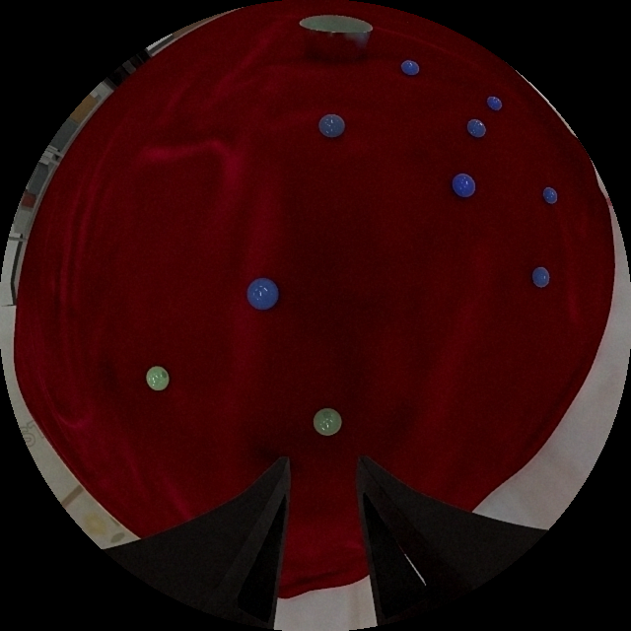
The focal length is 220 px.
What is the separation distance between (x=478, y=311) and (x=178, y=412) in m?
0.184

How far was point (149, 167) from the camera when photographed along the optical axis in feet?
0.300

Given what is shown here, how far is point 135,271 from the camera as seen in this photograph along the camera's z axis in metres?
0.097

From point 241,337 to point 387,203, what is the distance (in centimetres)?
9.7

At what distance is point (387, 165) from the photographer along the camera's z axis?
0.092 m

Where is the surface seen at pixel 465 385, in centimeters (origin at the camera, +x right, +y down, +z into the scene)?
(8.8, 4.1, 10.2)

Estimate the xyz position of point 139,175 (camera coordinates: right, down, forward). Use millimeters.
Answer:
(-120, -95, 92)

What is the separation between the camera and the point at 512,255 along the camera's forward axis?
95 mm

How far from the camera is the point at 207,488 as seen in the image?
110 millimetres

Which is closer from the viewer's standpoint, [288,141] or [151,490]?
[288,141]

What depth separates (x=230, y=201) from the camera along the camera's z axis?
0.094 m

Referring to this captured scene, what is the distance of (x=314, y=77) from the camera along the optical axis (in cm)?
8.5

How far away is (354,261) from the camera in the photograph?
9.7cm

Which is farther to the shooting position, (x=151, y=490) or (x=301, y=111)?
(x=151, y=490)

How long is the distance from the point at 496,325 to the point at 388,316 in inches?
2.90

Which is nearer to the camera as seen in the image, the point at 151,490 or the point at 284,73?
the point at 284,73

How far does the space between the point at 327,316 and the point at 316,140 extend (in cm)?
9.5
